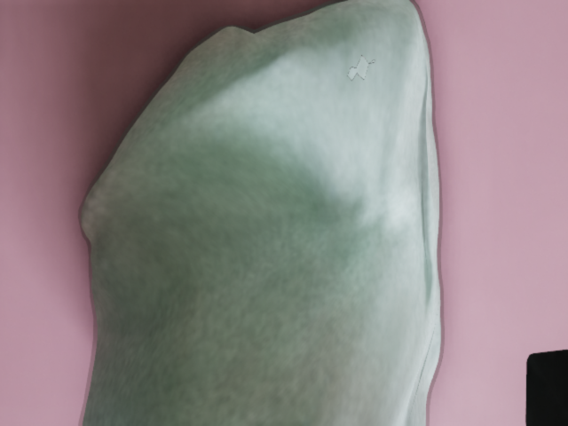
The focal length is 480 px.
Q: What's the depth of the point at [566, 71] in this frame?
A: 0.133 metres
Q: Estimate the camera's range to the point at [552, 335].
A: 0.144 metres
Q: Between the point at [73, 192] and the point at [81, 62], what's the distance?
A: 0.036 metres
Q: How distant is the point at [566, 71] from the point at [495, 72]?
A: 0.020 metres
Q: How much distance separates the camera from the point at [73, 192]?
A: 0.138 metres
